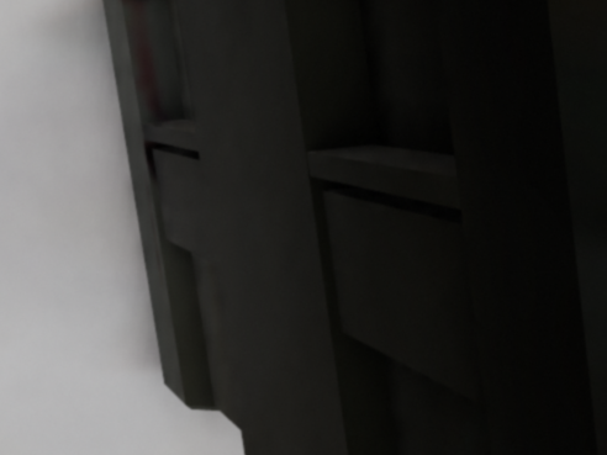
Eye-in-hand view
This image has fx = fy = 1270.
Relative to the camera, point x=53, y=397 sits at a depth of 0.452 m.
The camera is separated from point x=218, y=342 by 0.391 m.
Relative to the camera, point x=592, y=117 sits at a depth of 0.162 m.
